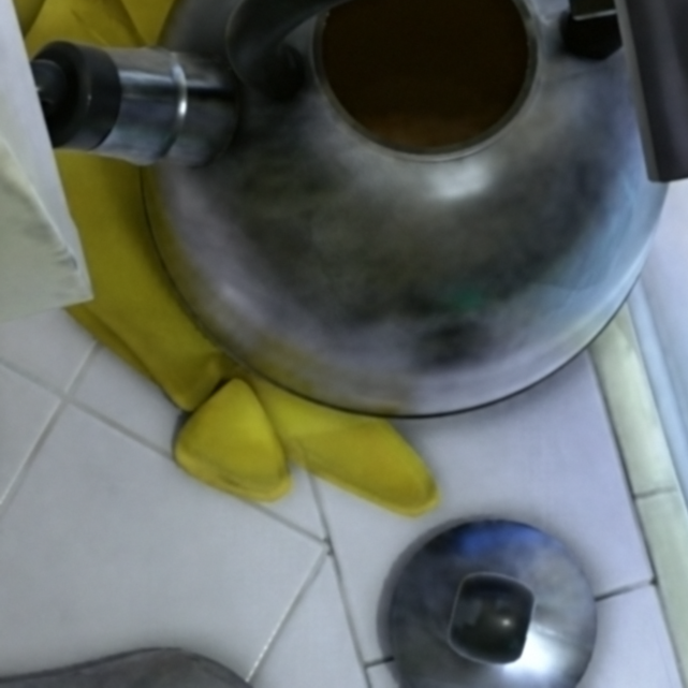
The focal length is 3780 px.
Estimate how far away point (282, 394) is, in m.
1.359
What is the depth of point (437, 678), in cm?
133.0
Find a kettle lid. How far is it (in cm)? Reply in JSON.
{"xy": [462, 583], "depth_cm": 131.4}
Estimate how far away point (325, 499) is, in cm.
136.3
